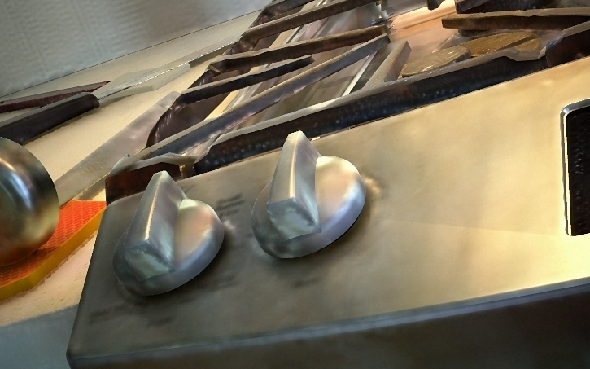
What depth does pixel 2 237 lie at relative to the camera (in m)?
0.894

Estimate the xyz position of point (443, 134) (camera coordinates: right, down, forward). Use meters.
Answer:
(0.065, -0.022, 0.764)

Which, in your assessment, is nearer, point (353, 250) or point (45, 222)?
point (353, 250)

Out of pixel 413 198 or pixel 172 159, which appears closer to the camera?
pixel 413 198

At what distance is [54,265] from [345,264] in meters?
0.224

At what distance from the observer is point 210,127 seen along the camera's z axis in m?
0.879

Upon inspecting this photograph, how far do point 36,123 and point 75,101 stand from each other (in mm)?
33

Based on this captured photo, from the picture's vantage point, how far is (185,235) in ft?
2.510

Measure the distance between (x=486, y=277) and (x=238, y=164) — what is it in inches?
6.85

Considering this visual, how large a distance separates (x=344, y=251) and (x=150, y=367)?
9.8cm

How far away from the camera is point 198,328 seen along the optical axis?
73.7 centimetres

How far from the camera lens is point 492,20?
0.867 meters

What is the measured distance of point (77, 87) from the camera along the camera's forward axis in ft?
4.475

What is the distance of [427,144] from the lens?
764 millimetres

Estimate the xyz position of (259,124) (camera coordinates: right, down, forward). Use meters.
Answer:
(-0.017, -0.029, 0.833)

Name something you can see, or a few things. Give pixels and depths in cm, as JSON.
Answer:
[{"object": "range knob", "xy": [309, 186], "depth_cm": 74.1}, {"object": "dark handled knife", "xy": [26, 130], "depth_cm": 125.8}]

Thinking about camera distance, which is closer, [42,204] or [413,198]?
[413,198]

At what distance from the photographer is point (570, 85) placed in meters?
0.750
